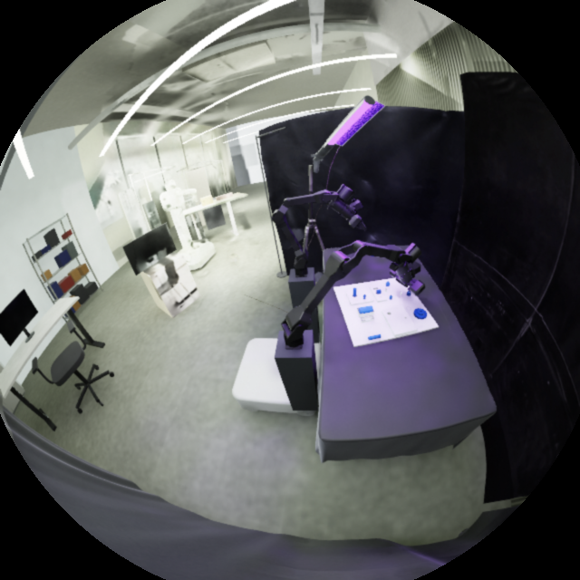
Let me know the depth of pixel (379, 467). Give it in cm.
Answer:
It's about 87.4 cm away.
The light stand @ (356, 119) — depth? Give it in cm.
Answer:
Somewhere near 61.1 cm.
Along the viewing direction, how far away is the white task board @ (385, 314)? Give it in cm.
Answer:
About 83.9 cm from the camera.
Need depth of pixel (259, 459) from the camera. Give it in cm.
Answer:
Looks like 102.9 cm.
Need depth of pixel (229, 494) from the camera. Give it in cm.
Answer:
Pixel (229, 494) sits about 83.4 cm away.
depth of pixel (466, 400)
Give it in cm.
Answer:
I'd say 47.6 cm.
